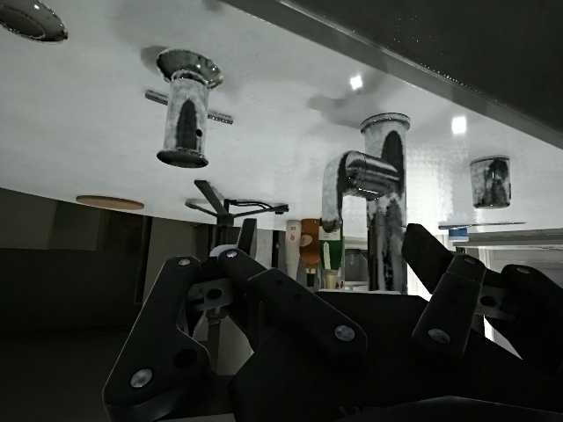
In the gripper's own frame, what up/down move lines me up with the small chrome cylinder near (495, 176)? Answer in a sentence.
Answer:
The TCP, moving up or down in the end effector's frame to center on the small chrome cylinder near (495, 176), needs to go 2.5 cm down.
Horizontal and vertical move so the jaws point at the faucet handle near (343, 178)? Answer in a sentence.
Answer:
Relative to where the gripper currently aims, the faucet handle near (343, 178) lies 2.8 cm right and 0.7 cm up.
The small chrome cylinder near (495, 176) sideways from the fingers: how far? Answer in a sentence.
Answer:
For the fingers to line up with the small chrome cylinder near (495, 176), the hand should shift 26.1 cm right.
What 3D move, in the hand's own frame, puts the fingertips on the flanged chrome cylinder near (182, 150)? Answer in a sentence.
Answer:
The displacement from the fingertips to the flanged chrome cylinder near (182, 150) in the end-effector frame is 9.9 cm left, 4.0 cm up and 4.0 cm forward.
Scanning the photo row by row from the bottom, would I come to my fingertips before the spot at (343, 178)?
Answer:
Yes.
